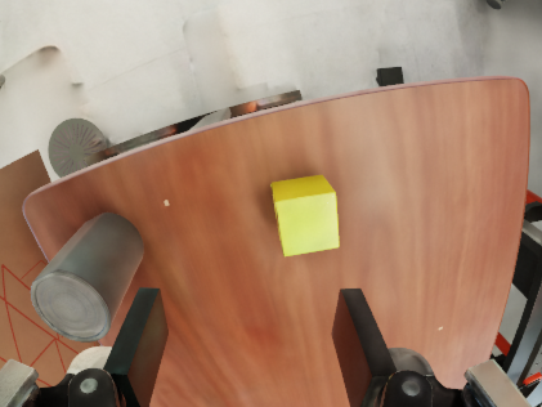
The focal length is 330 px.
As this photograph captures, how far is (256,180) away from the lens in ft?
0.578

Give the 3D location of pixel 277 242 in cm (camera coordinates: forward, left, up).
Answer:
(19.1, -0.4, -2.3)

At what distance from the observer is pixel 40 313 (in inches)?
4.89

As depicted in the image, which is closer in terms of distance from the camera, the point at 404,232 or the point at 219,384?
the point at 404,232

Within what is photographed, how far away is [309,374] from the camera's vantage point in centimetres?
23.9

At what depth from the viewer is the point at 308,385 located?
245mm

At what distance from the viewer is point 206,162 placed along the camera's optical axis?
0.170m

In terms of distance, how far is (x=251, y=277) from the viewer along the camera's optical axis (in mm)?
199

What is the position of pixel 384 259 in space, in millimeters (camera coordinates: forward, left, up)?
(201, -74, -35)

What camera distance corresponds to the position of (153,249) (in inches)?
7.34

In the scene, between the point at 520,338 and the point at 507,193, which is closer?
the point at 507,193

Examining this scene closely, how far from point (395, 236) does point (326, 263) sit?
48mm

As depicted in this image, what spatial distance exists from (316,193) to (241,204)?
4.7 centimetres

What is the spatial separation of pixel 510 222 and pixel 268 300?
0.188m

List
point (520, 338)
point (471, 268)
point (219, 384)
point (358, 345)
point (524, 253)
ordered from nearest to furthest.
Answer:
point (358, 345)
point (471, 268)
point (219, 384)
point (520, 338)
point (524, 253)

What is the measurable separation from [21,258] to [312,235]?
0.202 m

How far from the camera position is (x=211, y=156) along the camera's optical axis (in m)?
0.169

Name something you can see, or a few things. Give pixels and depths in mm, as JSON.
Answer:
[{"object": "grey cylinder", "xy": [92, 273], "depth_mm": 126}, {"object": "yellow cube", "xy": [305, 219], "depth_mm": 155}]
